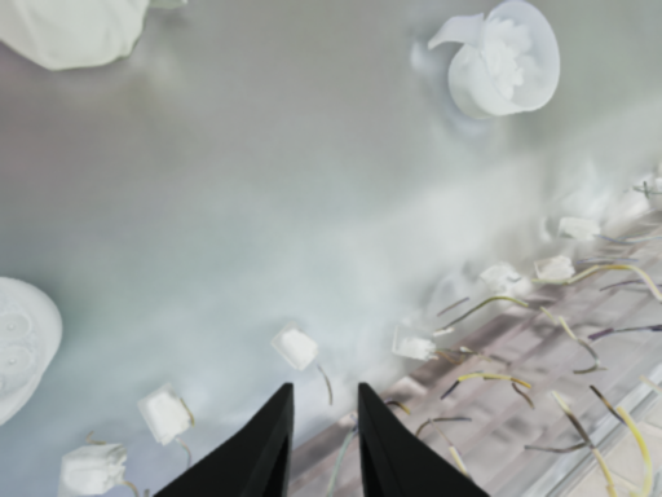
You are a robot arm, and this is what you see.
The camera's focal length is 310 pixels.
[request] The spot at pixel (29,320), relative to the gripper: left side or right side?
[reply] left
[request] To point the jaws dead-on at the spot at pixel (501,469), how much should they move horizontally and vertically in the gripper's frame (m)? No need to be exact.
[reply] 0.11 to the right / 0.11 down
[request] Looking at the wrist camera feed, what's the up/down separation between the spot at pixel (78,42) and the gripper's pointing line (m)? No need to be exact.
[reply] 0.14 up
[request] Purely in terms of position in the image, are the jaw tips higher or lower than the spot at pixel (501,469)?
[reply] higher
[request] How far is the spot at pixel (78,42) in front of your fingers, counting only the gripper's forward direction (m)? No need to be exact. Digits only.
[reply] 0.12
